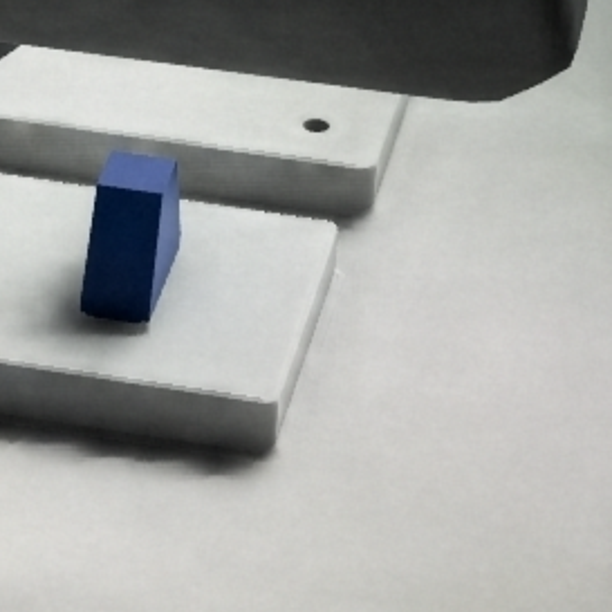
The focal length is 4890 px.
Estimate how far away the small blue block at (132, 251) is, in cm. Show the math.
True span ≈ 2.3 cm
Edge pixels: (123, 320), (146, 155)
Apparent span = sqrt((146 - 123)^2 + (320 - 155)^2) = 167 px
Depth = focal length * true span / apparent span = 4890 * 2.3 / 167 = 67.3 cm
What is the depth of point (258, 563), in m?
0.617
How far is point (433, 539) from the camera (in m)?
0.623
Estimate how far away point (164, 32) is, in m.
0.579
